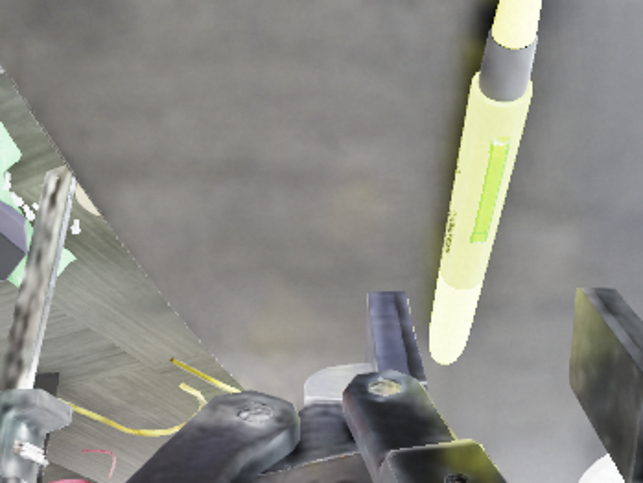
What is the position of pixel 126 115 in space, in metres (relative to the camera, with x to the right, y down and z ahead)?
(-0.044, -0.029, 0.199)

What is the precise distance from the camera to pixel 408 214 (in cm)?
23.1

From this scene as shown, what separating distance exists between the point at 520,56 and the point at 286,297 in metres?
0.122

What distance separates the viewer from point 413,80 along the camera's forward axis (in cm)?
19.0

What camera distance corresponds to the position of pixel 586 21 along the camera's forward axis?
17.7cm

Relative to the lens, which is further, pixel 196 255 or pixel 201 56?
pixel 196 255

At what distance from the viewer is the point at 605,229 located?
237mm

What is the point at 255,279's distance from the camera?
0.847 ft

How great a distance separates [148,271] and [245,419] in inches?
5.69

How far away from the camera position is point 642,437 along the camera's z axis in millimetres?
136

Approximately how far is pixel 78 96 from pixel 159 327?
1591 mm

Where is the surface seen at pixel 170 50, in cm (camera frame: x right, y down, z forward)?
(-3.1, -4.0, 18.3)

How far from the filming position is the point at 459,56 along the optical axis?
18.4 cm

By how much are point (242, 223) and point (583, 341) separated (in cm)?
10.3

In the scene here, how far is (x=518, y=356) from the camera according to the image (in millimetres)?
302

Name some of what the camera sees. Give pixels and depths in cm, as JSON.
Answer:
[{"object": "yellow-green marker", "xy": [500, 131], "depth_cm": 18.5}]
